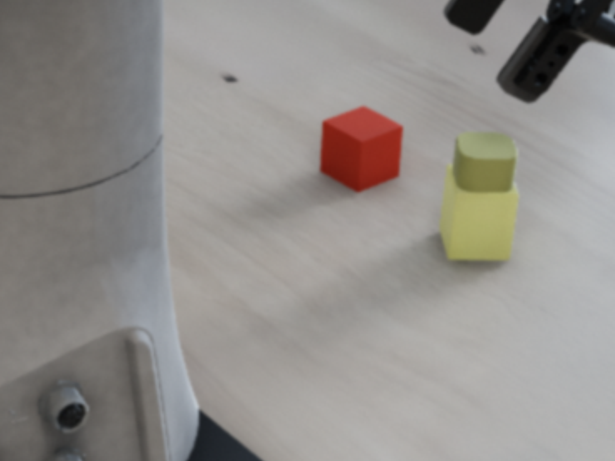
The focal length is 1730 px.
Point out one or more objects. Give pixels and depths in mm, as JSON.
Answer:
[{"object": "red cube", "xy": [348, 157], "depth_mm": 903}]

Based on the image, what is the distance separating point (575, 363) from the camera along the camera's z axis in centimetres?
78.0

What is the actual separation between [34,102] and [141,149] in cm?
5.3

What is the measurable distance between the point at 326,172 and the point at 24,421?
1.114 feet

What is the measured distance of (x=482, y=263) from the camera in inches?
33.50

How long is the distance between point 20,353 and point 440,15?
1.863 feet

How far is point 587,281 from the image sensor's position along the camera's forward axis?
2.758 ft

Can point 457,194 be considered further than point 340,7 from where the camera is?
No

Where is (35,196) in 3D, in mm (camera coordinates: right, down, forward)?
(-93, -12, 591)

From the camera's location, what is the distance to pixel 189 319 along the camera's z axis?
79.6 centimetres

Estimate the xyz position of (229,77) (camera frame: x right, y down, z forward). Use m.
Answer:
(-0.046, -0.090, 1.020)

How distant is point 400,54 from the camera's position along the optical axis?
105.8 cm

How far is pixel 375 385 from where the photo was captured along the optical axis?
0.758 m

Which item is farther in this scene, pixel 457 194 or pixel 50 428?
pixel 457 194

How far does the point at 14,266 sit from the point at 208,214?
287mm

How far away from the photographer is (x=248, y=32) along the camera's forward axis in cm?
107.7

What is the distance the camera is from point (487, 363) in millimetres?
777

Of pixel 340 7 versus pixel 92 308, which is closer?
pixel 92 308
